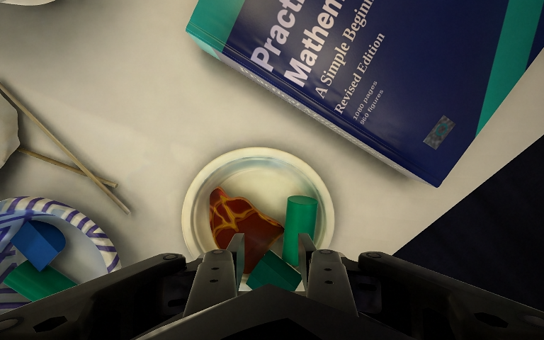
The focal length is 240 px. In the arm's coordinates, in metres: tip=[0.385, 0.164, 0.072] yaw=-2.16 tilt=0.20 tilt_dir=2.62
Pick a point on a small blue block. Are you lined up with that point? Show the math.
Small blue block: at (42, 242)
Spot straight below the gripper: (270, 202)
Gap right in the image ≈ -0.218 m
Gap up in the image ≈ -0.032 m
Image right, in the arm's axes = (cos(yaw), sin(yaw)) = (cos(-2.16), sin(-2.16)) = (-0.556, -0.831)
Image up, in the arm's axes = (-sin(yaw), cos(yaw)) = (0.831, -0.556)
Move = gap right × image right + gap up × image up = -0.218 × (-0.556, -0.831) + (-0.032) × (0.831, -0.556) = (0.095, 0.199) m
Target = tip + move = (0.385, 0.164) + (0.095, 0.199) = (0.480, 0.363) m
Length of the move = √(0.095² + 0.199²) = 0.221 m
Lined up (within 0.02 m)? 0.221 ≥ 0.02, so no
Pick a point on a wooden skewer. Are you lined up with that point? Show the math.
Wooden skewer: at (45, 159)
Spot straight below the gripper: (270, 202)
Gap right in the image ≈ -0.215 m
Gap up in the image ≈ 0.045 m
Image right, in the arm's axes = (cos(yaw), sin(yaw)) = (cos(-2.16), sin(-2.16)) = (-0.556, -0.831)
Image up, in the arm's axes = (-sin(yaw), cos(yaw)) = (0.831, -0.556)
Move = gap right × image right + gap up × image up = -0.215 × (-0.556, -0.831) + 0.045 × (0.831, -0.556) = (0.157, 0.154) m
Target = tip + move = (0.385, 0.164) + (0.157, 0.154) = (0.542, 0.318) m
Length of the move = √(0.157² + 0.154²) = 0.220 m
Lined up (within 0.02 m)? 0.220 ≥ 0.02, so no
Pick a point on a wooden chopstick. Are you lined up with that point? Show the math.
Wooden chopstick: at (87, 171)
Spot straight below the gripper: (270, 202)
Gap right in the image ≈ -0.176 m
Gap up in the image ≈ 0.034 m
Image right, in the arm's axes = (cos(yaw), sin(yaw)) = (cos(-2.16), sin(-2.16)) = (-0.556, -0.831)
Image up, in the arm's axes = (-sin(yaw), cos(yaw)) = (0.831, -0.556)
Move = gap right × image right + gap up × image up = -0.176 × (-0.556, -0.831) + 0.034 × (0.831, -0.556) = (0.126, 0.127) m
Target = tip + move = (0.385, 0.164) + (0.126, 0.127) = (0.511, 0.291) m
Length of the move = √(0.126² + 0.127²) = 0.179 m
Lined up (within 0.02 m)? 0.179 ≥ 0.02, so no
